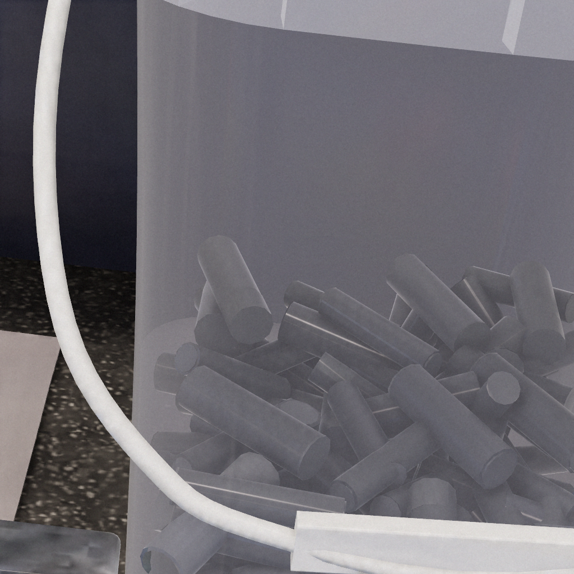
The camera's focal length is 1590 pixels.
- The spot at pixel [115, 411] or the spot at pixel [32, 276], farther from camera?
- the spot at pixel [32, 276]
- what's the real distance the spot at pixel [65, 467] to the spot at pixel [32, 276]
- 12.1 centimetres
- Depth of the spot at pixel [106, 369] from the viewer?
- 55.2 centimetres
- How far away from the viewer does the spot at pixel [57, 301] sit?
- 36.8 centimetres
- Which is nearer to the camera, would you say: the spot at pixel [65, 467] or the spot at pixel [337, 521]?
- the spot at pixel [337, 521]
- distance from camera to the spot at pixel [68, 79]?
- 57.5 centimetres
